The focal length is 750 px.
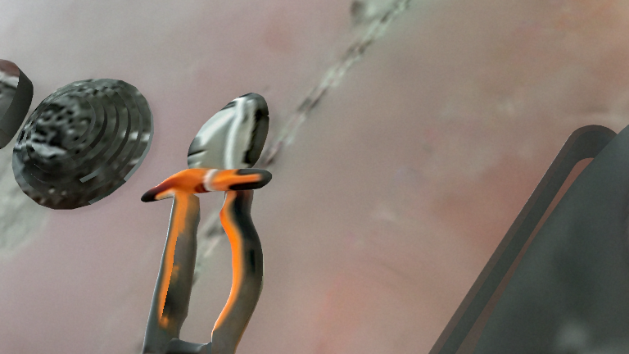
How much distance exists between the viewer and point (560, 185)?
1.512 ft

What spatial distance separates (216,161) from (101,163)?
0.091 meters

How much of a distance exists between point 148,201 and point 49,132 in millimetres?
104

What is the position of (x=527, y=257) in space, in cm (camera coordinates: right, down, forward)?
(11.4, 4.3, 40.2)

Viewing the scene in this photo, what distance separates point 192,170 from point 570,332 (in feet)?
0.868

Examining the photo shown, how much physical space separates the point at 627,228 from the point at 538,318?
0.225 ft

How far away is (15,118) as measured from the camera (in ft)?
1.977

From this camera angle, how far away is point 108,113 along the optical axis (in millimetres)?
565

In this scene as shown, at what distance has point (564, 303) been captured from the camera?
0.384 m

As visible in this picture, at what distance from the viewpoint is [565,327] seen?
0.378 metres

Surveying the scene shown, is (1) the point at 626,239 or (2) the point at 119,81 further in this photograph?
(2) the point at 119,81

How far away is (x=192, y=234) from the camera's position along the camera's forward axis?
49.7 centimetres

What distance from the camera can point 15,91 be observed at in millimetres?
601

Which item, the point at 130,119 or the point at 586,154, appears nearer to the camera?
the point at 586,154

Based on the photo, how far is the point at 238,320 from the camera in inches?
17.91

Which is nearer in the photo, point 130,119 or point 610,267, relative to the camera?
point 610,267

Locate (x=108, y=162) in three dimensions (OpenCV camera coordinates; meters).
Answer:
(-0.150, -0.010, 0.551)
